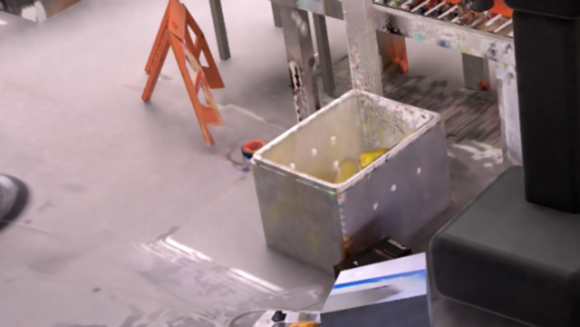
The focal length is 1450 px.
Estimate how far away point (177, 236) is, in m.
4.548
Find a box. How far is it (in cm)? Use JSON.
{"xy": [321, 204], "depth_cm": 412.9}
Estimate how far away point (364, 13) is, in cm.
444.8
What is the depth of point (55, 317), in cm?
426.9
